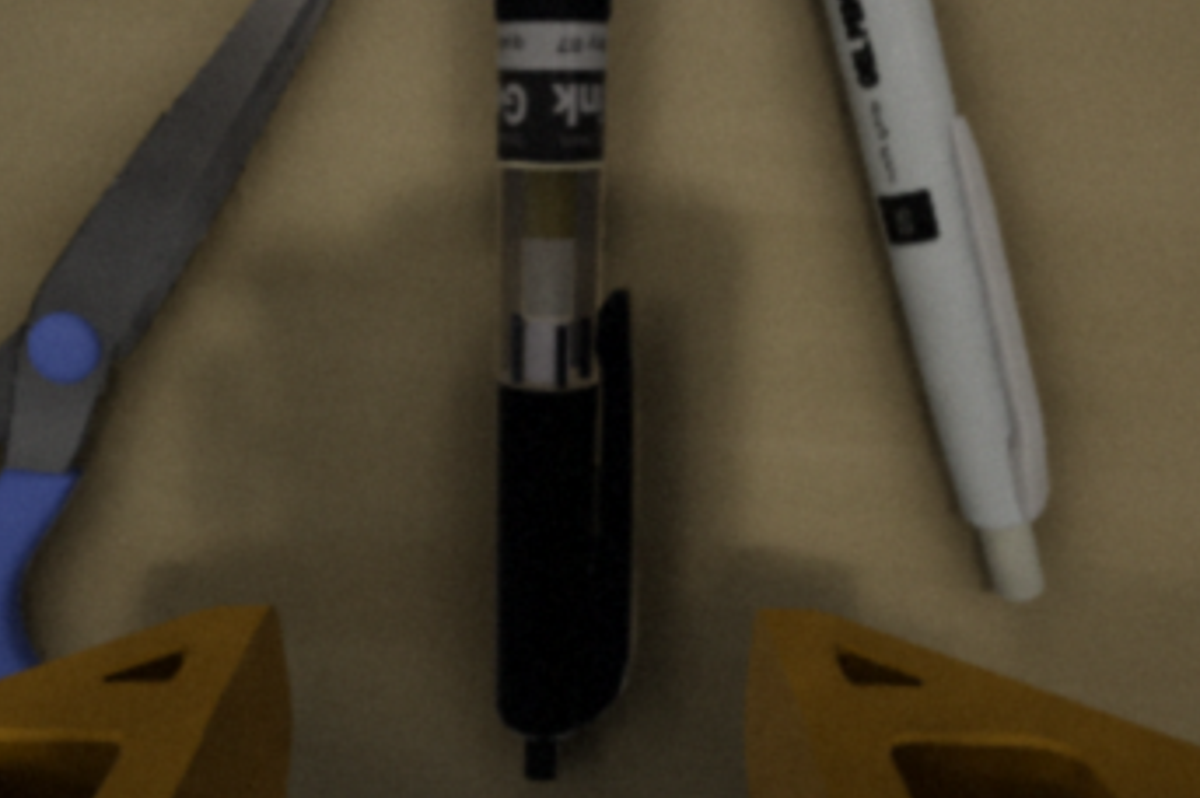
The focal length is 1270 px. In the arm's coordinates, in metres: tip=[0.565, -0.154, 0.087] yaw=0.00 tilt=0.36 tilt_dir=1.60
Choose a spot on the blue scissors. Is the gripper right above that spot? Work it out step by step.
Blue scissors: pixel (89, 313)
Where the gripper would land: (531, 460)
Error right in the image ~ -0.052 m
Error up in the image ~ 0.016 m
Image right, in the arm's axes = (cos(yaw), sin(yaw)) = (cos(0.00), sin(0.00)) = (1.000, 0.000)
Image up, in the arm's axes = (-sin(yaw), cos(yaw)) = (0.000, 1.000)
Move = error right * image right + error up * image up = -0.052 * (1.000, 0.000) + 0.016 * (0.000, 1.000) = (-0.052, 0.016) m
New position = tip + move = (0.565, -0.154) + (-0.052, 0.016) = (0.513, -0.138) m
Length of the move = sqrt((-0.052)**2 + 0.016**2) = 0.054 m
Lined up (within 0.02 m)? 0.054 >= 0.02, so no
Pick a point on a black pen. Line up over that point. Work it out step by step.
Black pen: pixel (593, 358)
Where the gripper would land: (531, 460)
Error right in the image ~ 0.007 m
Error up in the image ~ 0.011 m
Image right, in the arm's axes = (cos(yaw), sin(yaw)) = (cos(0.00), sin(0.00)) = (1.000, 0.000)
Image up, in the arm's axes = (-sin(yaw), cos(yaw)) = (0.000, 1.000)
Move = error right * image right + error up * image up = 0.007 * (1.000, 0.000) + 0.011 * (0.000, 1.000) = (0.007, 0.011) m
New position = tip + move = (0.565, -0.154) + (0.007, 0.011) = (0.572, -0.143) m
Length of the move = sqrt(0.007**2 + 0.011**2) = 0.013 m
Lined up to begin with (within 0.02 m)? 0.013 < 0.02, so yes
